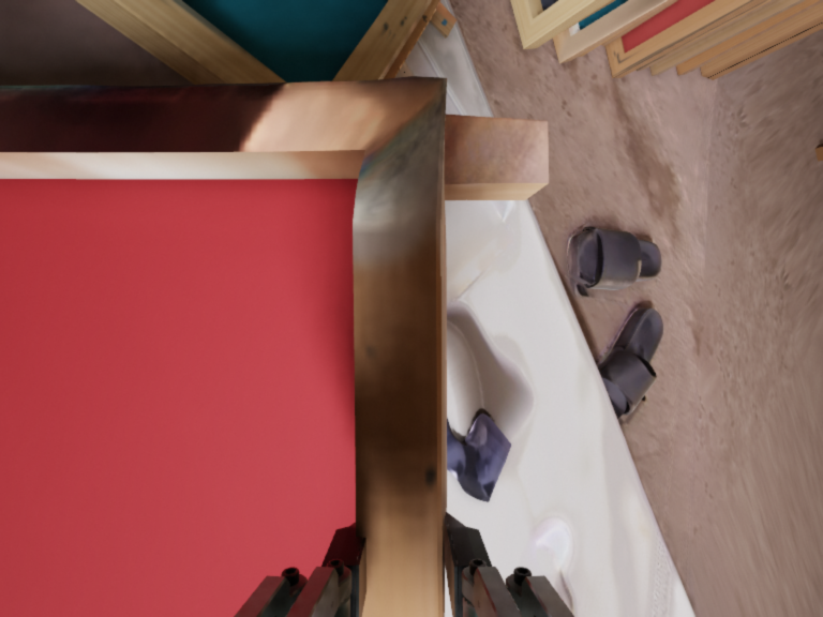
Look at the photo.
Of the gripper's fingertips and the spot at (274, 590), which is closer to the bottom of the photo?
The spot at (274, 590) is closer to the bottom edge than the gripper's fingertips.
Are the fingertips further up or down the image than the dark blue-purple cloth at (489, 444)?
The fingertips are further down in the image.
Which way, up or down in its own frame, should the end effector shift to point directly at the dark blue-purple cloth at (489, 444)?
You'd move down.
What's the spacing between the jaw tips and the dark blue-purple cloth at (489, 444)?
It measures 37.0cm.
